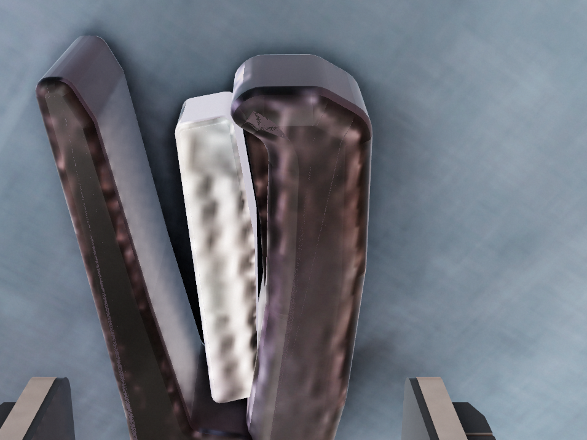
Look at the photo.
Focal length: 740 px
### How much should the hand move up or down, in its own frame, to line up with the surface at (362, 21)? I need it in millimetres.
Up: 80 mm.

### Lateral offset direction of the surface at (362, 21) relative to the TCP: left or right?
Right.

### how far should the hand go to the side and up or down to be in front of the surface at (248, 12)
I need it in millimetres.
Right: 3 mm; up: 82 mm.

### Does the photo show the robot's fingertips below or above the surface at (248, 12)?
Below.

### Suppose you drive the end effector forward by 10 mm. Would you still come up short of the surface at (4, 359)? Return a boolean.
True

